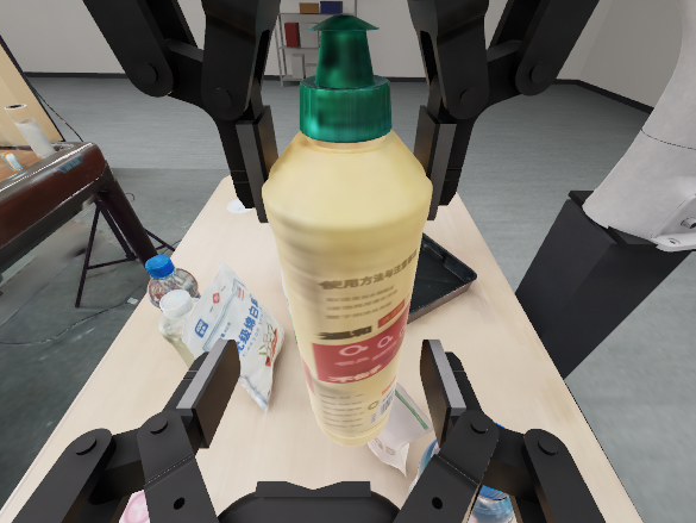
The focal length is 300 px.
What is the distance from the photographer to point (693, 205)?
1.411ft

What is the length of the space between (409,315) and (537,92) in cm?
42.0

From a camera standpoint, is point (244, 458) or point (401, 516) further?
point (244, 458)

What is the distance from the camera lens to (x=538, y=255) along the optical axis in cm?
66.9

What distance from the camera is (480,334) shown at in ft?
1.63

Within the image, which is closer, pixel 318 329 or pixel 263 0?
pixel 263 0

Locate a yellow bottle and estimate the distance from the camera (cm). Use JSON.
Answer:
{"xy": [331, 247], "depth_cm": 9.0}

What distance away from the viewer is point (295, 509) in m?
0.08

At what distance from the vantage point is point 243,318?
0.38 m

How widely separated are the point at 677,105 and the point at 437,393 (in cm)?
56.3

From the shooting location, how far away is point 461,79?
0.267ft

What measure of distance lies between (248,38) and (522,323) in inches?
22.50

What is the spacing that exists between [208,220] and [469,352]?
646 mm

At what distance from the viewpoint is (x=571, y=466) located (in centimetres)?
8.3

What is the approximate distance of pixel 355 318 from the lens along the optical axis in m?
0.11

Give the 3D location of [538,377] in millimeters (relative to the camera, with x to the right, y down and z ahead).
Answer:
(283, 171, 442)

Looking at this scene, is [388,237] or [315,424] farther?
[315,424]

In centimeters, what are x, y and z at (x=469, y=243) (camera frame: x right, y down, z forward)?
(27.7, -4.1, 67.7)
